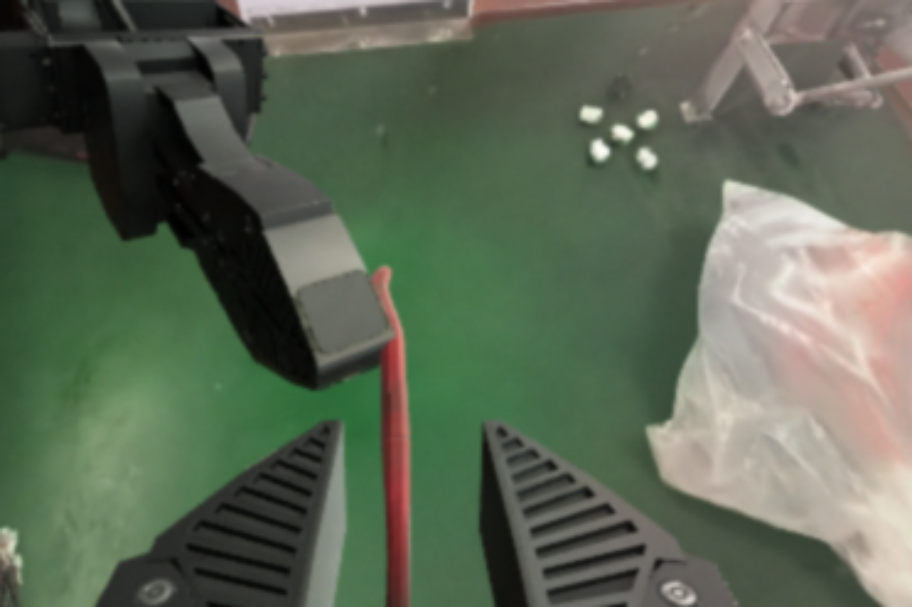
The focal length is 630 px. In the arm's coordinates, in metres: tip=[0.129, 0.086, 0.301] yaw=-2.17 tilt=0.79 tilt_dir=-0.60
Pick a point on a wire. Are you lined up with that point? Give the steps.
Wire: at (397, 524)
Where the gripper would land if lowered straight down: (407, 576)
Offset right in the picture ≈ -0.004 m
Offset up in the picture ≈ -0.008 m, after correcting for the viewing angle (in raw pixels, the point is above the landing spot)
Picture right, in the arm's axes = (cos(yaw), sin(yaw)) = (cos(-2.17), sin(-2.17)) = (-0.564, -0.826)
Picture up, in the arm's axes = (-sin(yaw), cos(yaw)) = (0.826, -0.564)
Move = offset right · picture right + offset up · picture up = -0.004 · (-0.564, -0.826) + (-0.008) · (0.826, -0.564) = (-0.004, 0.008) m
New position = tip + move = (0.129, 0.086) + (-0.004, 0.008) = (0.125, 0.094) m
Distance to move = √((-0.004)² + 0.008²) = 0.009 m
Lined up (within 0.02 m)? 0.009 < 0.02, so yes
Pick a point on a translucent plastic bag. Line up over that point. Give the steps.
Translucent plastic bag: at (837, 350)
Where the gripper would land if lowered straight down: (407, 576)
Offset right in the picture ≈ 0.264 m
Offset up in the picture ≈ 0.120 m
Picture right, in the arm's axes = (cos(yaw), sin(yaw)) = (cos(-2.17), sin(-2.17)) = (-0.564, -0.826)
Picture up, in the arm's axes = (-sin(yaw), cos(yaw)) = (0.826, -0.564)
Move = offset right · picture right + offset up · picture up = 0.264 · (-0.564, -0.826) + 0.120 · (0.826, -0.564) = (-0.050, -0.286) m
New position = tip + move = (0.129, 0.086) + (-0.050, -0.286) = (0.079, -0.200) m
Distance to move = √((-0.050)² + (-0.286)²) = 0.290 m
Already lined up (within 0.02 m)? 0.290 ≥ 0.02, so no
